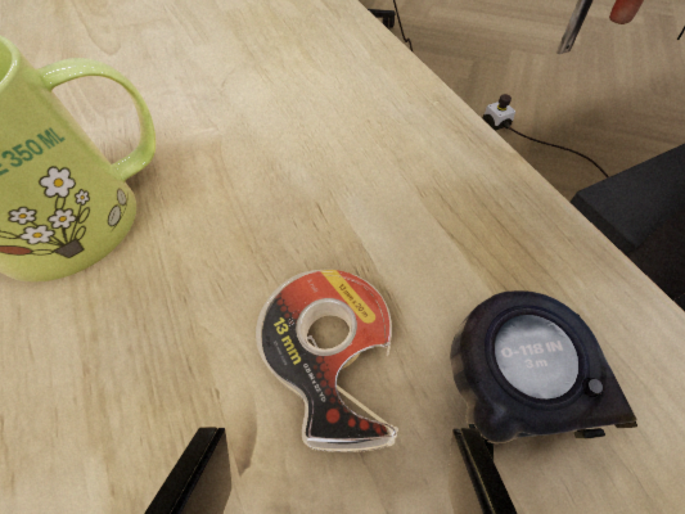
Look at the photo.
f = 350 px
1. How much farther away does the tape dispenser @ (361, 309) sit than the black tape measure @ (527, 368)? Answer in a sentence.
The tape dispenser @ (361, 309) sits 1.4 inches further back.
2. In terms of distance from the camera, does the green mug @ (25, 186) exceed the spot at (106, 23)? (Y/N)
N.
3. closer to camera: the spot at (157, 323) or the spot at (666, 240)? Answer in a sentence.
That would be the spot at (157, 323).
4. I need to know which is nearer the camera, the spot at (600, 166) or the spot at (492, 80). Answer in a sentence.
I'd say the spot at (600, 166).
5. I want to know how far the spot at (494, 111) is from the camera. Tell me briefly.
Roughly 48.0 inches from the viewpoint.
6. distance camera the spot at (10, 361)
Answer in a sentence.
I'd estimate 7.4 inches.
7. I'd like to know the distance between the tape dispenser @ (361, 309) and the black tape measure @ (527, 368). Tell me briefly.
Close to 3.1 inches.
